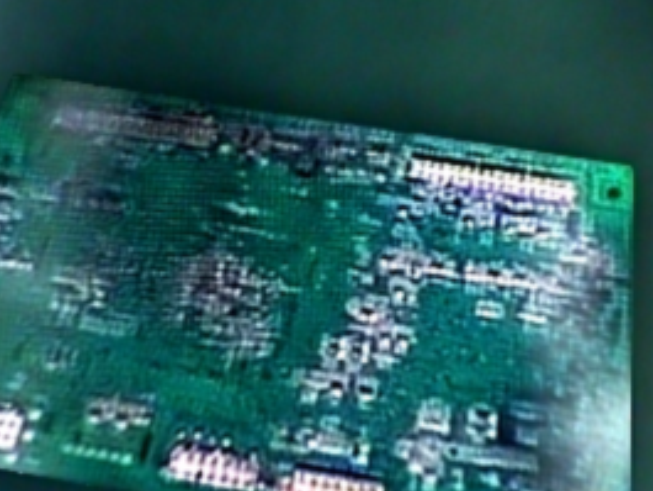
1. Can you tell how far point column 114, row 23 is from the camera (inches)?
Along the camera's viewing axis, point column 114, row 23 is 5 inches out.
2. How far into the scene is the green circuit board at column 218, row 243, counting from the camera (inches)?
The distance between the camera and the green circuit board at column 218, row 243 comes out to 4 inches.
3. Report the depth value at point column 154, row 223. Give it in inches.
Measured from the camera, point column 154, row 223 is 4 inches away.
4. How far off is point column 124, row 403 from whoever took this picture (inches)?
The range from the camera to point column 124, row 403 is 4 inches.
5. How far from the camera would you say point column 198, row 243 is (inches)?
In camera coordinates, point column 198, row 243 has a depth of 4 inches.
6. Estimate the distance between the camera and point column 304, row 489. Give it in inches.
From the look of it, point column 304, row 489 is 4 inches from the camera.
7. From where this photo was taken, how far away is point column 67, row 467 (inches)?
Looking through the camera, point column 67, row 467 is about 4 inches away.
